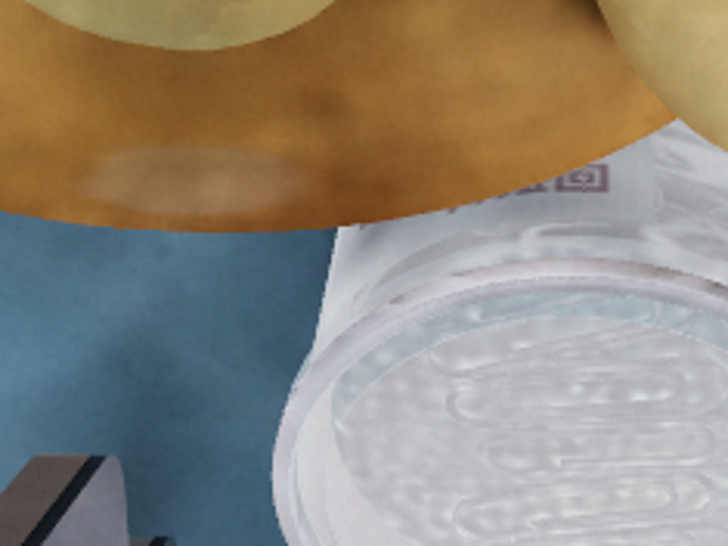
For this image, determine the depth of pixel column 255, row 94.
66 millimeters
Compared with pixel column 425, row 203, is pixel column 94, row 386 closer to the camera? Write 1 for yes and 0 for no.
0
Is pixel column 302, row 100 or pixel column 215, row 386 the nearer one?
pixel column 302, row 100
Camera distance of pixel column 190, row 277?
196 millimeters
